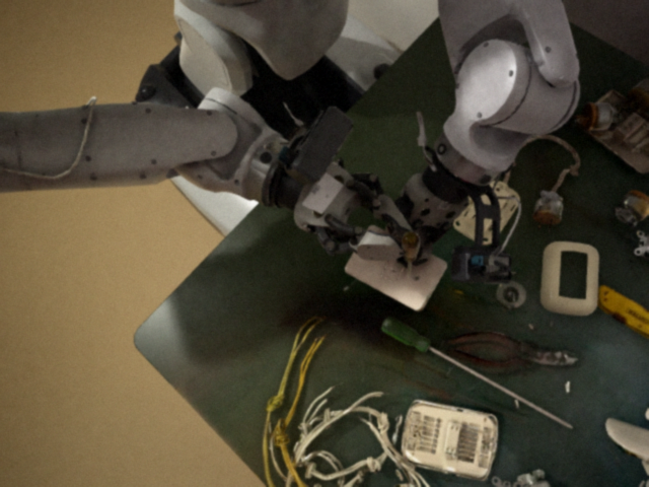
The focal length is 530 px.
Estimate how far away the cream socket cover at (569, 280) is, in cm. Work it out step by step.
Actual span ≈ 9.2 cm
Endpoints: (567, 314), (572, 242)
Span in pixels = √((572 − 567)² + (314 − 242)²) = 72 px
Depth = focal length × actual span ÷ span in pixels = 530 × 9.2 ÷ 72 = 67.7 cm
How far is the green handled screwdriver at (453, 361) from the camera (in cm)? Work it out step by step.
Actual span ≈ 25.4 cm
Endpoints: (383, 322), (572, 427)
Span in pixels = √((572 − 383)² + (427 − 322)²) = 216 px
Depth = focal length × actual span ÷ span in pixels = 530 × 25.4 ÷ 216 = 62.3 cm
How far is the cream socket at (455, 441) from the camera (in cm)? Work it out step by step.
Actual span ≈ 11.2 cm
Endpoints: (403, 430), (495, 450)
Span in pixels = √((495 − 403)² + (450 − 430)²) = 94 px
Depth = focal length × actual span ÷ span in pixels = 530 × 11.2 ÷ 94 = 63.1 cm
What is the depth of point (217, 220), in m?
1.206
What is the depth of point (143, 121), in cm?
53.6
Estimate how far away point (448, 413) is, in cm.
65.6
